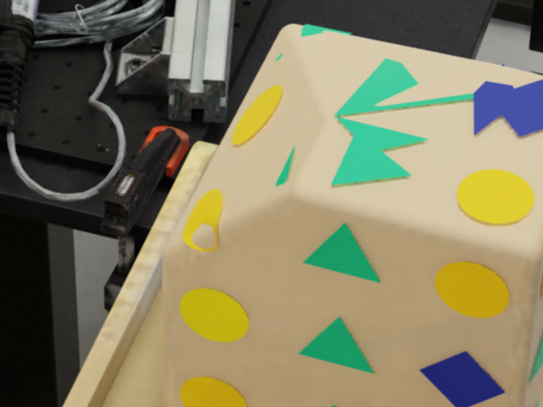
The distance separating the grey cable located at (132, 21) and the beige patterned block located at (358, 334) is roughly 75 centimetres.
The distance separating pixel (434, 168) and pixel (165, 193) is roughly 69 centimetres.
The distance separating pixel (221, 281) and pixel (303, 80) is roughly 11 centimetres.
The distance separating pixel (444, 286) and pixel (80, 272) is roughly 162 centimetres.
